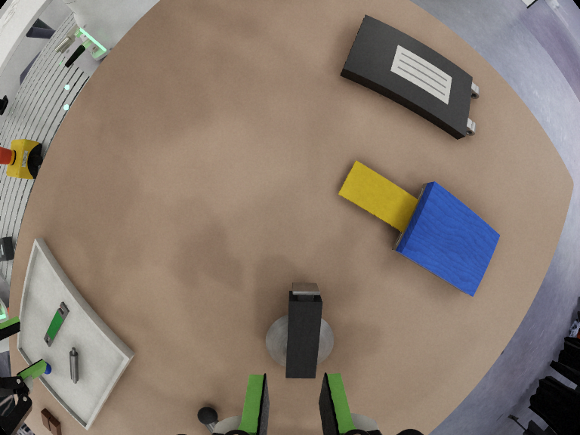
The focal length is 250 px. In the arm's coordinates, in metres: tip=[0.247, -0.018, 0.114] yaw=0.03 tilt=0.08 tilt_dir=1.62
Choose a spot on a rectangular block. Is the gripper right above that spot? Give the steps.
Rectangular block: pixel (464, 260)
Spot straight below the gripper: (293, 348)
Offset right in the picture ≈ 0.144 m
Offset up in the picture ≈ 0.053 m
Picture right, in the arm's axes = (cos(yaw), sin(yaw)) = (cos(0.03), sin(0.03)) = (1.000, 0.030)
Picture up, in the arm's axes = (-sin(yaw), cos(yaw)) = (-0.030, 1.000)
Move = offset right × picture right + offset up × picture up = 0.144 × (1.000, 0.030) + 0.053 × (-0.030, 1.000) = (0.142, 0.057) m
Goal = tip + move = (0.247, -0.018) + (0.142, 0.057) = (0.389, 0.039) m
Distance to move = √(0.142² + 0.057²) = 0.153 m
Lined up (within 0.02 m)? 0.153 ≥ 0.02, so no
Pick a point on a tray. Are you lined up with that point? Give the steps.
Tray: pixel (81, 331)
Spot straight below the gripper: (293, 348)
Offset right in the picture ≈ -0.236 m
Offset up in the picture ≈ -0.039 m (as if seen from straight overhead; perspective puts the point's pixel above the landing spot)
Picture right, in the arm's axes = (cos(yaw), sin(yaw)) = (cos(0.03), sin(0.03)) = (1.000, 0.030)
Picture up, in the arm's axes = (-sin(yaw), cos(yaw)) = (-0.030, 1.000)
Move = offset right × picture right + offset up × picture up = -0.236 × (1.000, 0.030) + (-0.039) × (-0.030, 1.000) = (-0.235, -0.046) m
Goal = tip + move = (0.247, -0.018) + (-0.235, -0.046) = (0.012, -0.064) m
Distance to move = √((-0.235)² + (-0.046)²) = 0.239 m
Lined up (within 0.02 m)? 0.239 ≥ 0.02, so no
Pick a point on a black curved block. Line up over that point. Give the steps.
Black curved block: pixel (414, 81)
Spot straight below the gripper: (293, 348)
Offset right in the picture ≈ 0.103 m
Offset up in the picture ≈ 0.205 m
Picture right, in the arm's axes = (cos(yaw), sin(yaw)) = (cos(0.03), sin(0.03)) = (1.000, 0.030)
Picture up, in the arm's axes = (-sin(yaw), cos(yaw)) = (-0.030, 1.000)
Move = offset right × picture right + offset up × picture up = 0.103 × (1.000, 0.030) + 0.205 × (-0.030, 1.000) = (0.097, 0.208) m
Goal = tip + move = (0.247, -0.018) + (0.097, 0.208) = (0.344, 0.190) m
Distance to move = √(0.097² + 0.208²) = 0.230 m
Lined up already (within 0.02 m)? 0.230 ≥ 0.02, so no
